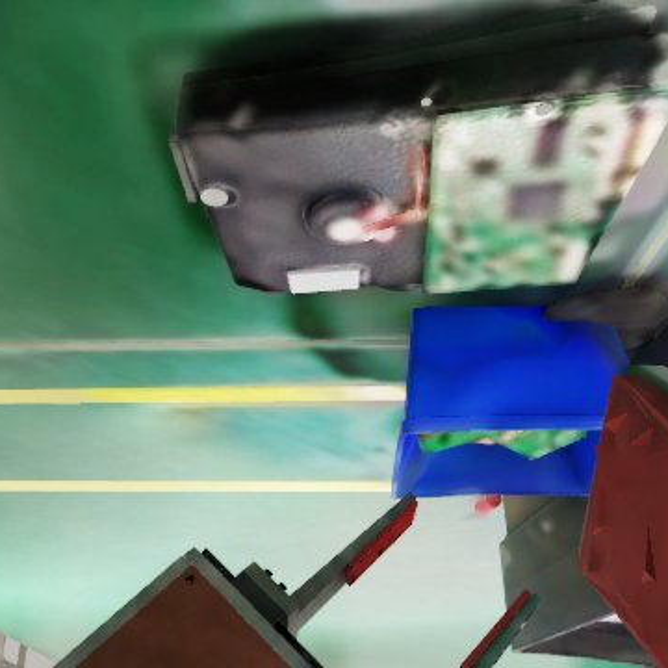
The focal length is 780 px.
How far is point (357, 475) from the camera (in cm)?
58.0
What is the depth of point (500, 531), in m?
0.693
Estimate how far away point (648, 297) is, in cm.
34.5
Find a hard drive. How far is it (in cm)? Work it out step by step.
Position in the image: (468, 182)
Endpoints: (204, 208), (663, 128)
Size in the image = √((663 − 204)² + (208 − 128)²) = 466 px
Actual size ≈ 14.6 cm
Distance = focal length × actual size ÷ size in the image = 780 × 14.6 ÷ 466 = 24.4 cm
